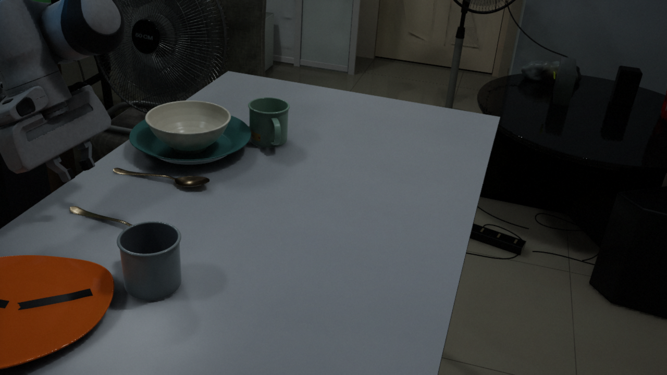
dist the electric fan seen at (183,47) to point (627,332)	166 centimeters
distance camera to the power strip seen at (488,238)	247 centimeters
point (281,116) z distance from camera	136 centimeters
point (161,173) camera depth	127 centimeters
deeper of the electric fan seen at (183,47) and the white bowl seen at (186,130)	the electric fan
